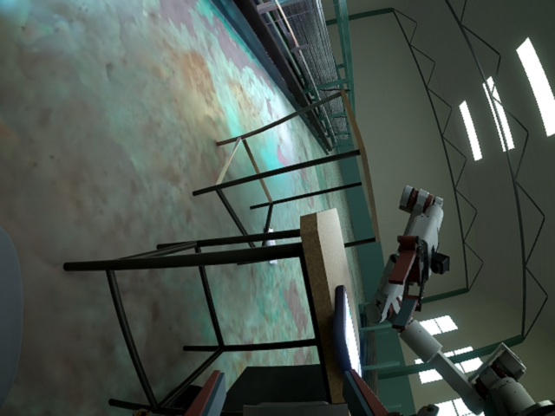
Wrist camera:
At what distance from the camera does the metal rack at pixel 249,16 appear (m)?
1.562 metres
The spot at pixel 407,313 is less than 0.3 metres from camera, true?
No
